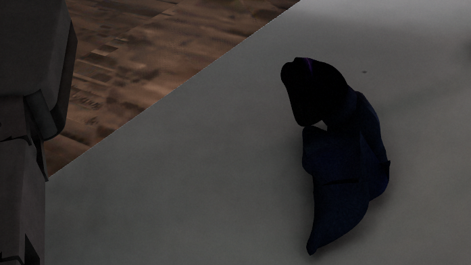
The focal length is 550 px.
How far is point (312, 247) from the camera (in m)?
0.382
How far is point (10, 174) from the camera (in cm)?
26.3
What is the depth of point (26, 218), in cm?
25.5
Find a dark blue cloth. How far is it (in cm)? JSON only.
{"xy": [349, 152], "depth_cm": 42.4}
